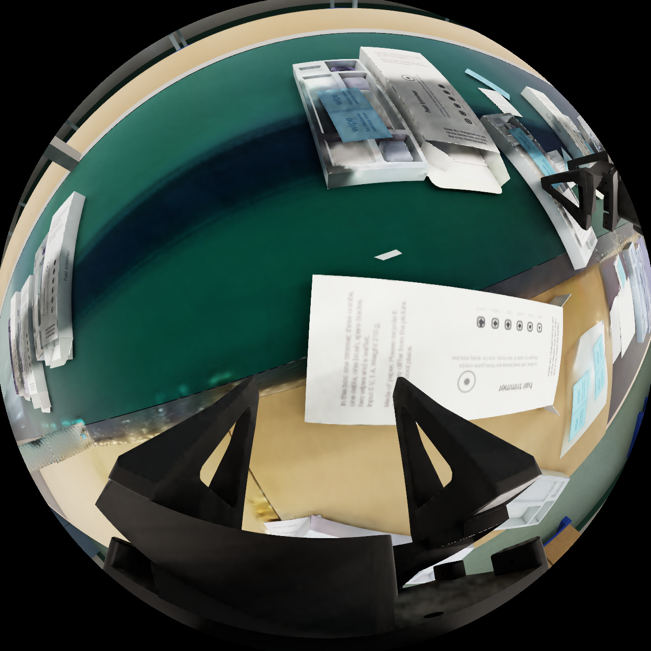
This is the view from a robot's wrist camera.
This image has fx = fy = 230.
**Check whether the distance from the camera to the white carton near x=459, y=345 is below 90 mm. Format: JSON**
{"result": false}

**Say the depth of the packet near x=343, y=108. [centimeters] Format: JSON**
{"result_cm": 16}

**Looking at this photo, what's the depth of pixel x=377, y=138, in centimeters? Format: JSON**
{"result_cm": 17}

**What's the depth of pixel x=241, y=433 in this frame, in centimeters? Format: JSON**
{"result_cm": 9}

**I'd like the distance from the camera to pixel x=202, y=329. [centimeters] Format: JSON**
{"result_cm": 19}

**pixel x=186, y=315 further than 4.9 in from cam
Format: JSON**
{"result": true}

